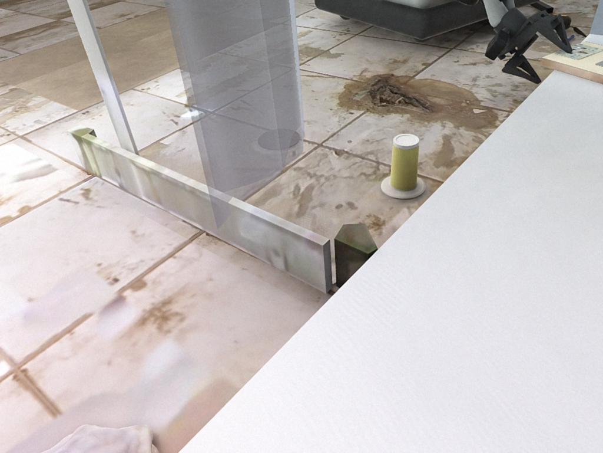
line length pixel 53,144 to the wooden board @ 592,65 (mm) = 1076
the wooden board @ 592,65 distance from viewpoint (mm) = 850
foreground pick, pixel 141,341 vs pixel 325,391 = pixel 325,391
